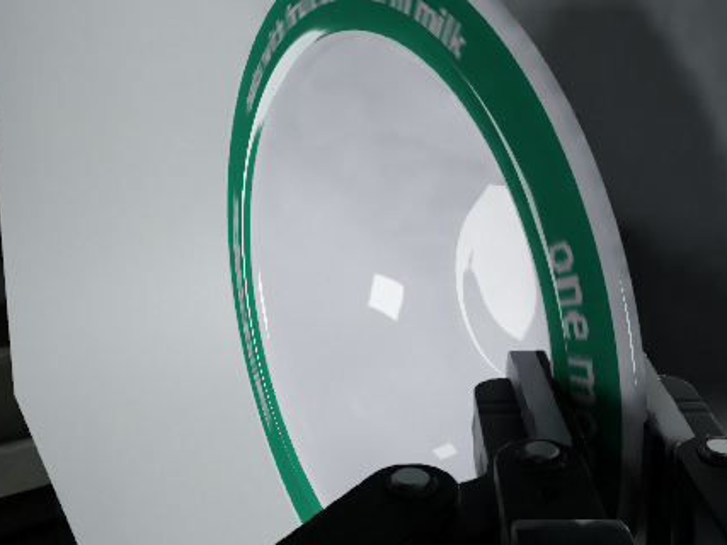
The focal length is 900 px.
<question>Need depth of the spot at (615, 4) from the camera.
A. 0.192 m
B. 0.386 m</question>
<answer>A</answer>
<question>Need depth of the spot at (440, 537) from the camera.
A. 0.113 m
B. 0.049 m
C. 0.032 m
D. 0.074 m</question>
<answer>A</answer>
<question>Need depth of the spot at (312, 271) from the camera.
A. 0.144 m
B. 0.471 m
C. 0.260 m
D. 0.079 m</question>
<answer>C</answer>
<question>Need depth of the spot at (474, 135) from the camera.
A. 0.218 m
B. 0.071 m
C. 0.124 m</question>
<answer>A</answer>
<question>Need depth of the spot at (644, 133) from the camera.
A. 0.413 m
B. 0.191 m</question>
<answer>B</answer>
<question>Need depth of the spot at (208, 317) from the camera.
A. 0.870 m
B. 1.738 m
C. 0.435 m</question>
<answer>C</answer>
